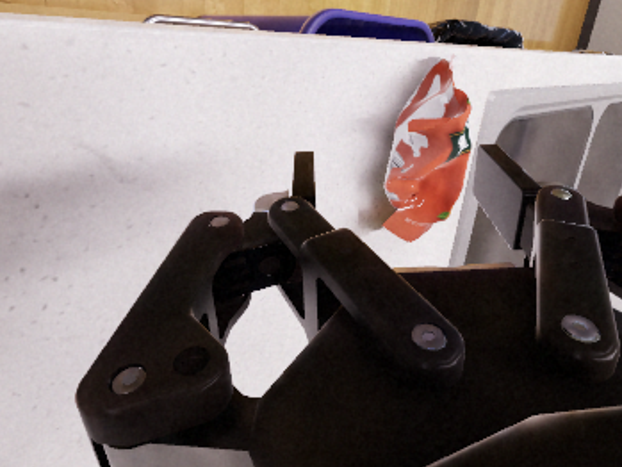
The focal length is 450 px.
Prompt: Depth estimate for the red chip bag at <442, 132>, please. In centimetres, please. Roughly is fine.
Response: Around 29 cm.

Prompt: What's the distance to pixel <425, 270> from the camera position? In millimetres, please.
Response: Estimated at 103 mm.

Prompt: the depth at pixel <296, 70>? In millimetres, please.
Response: Roughly 267 mm.

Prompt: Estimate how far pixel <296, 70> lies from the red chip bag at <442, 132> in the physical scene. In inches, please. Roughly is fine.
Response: It's about 4 in.

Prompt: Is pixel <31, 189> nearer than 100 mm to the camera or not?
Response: no

